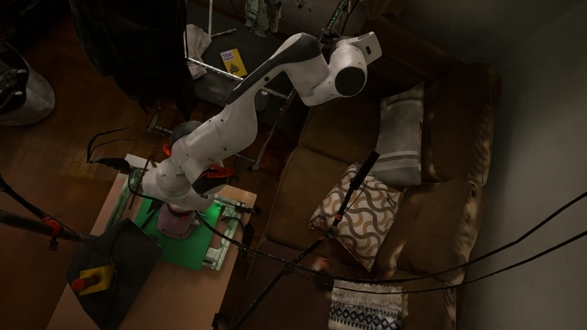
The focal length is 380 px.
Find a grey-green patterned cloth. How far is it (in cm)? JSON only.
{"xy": [261, 26], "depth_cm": 127.4}
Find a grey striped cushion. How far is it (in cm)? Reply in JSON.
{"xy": [402, 123], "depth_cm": 219.7}
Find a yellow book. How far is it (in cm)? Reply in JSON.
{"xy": [237, 69], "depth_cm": 220.7}
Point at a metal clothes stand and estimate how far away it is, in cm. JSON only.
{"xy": [276, 93], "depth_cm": 179.2}
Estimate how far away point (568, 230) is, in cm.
161.5
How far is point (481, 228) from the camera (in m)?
2.144
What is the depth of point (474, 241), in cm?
188.9
